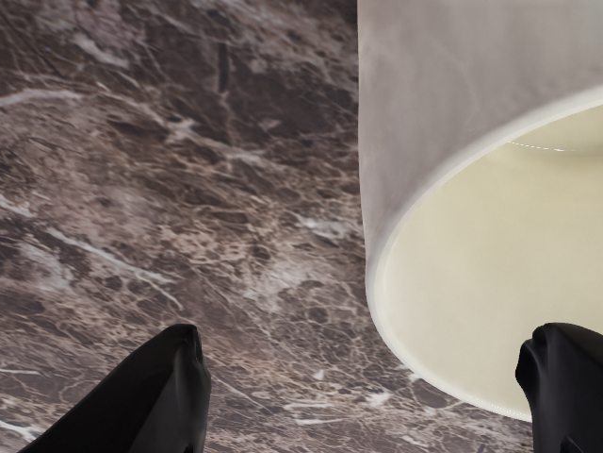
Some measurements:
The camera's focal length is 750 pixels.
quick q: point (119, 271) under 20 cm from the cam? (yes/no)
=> No
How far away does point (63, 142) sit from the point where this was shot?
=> 22.4 cm
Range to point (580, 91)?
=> 8.1 cm
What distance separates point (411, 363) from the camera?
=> 13.1 cm
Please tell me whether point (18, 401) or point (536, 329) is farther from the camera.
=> Point (18, 401)
